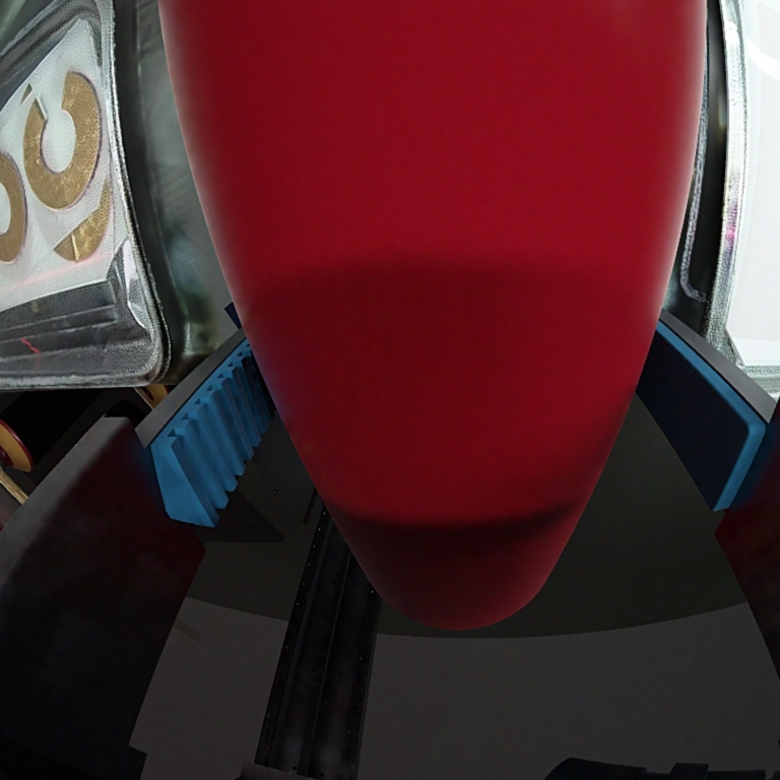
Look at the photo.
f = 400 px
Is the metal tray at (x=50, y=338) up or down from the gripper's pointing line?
Down.
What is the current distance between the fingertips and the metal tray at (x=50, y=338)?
32.6 centimetres.
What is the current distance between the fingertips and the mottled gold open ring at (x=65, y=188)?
25.3 centimetres.
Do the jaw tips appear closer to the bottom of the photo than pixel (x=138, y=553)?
No.
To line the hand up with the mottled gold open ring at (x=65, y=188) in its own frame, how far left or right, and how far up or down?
Left 22.4 centimetres, then up 6.1 centimetres.
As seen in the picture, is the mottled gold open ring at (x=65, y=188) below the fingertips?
No.
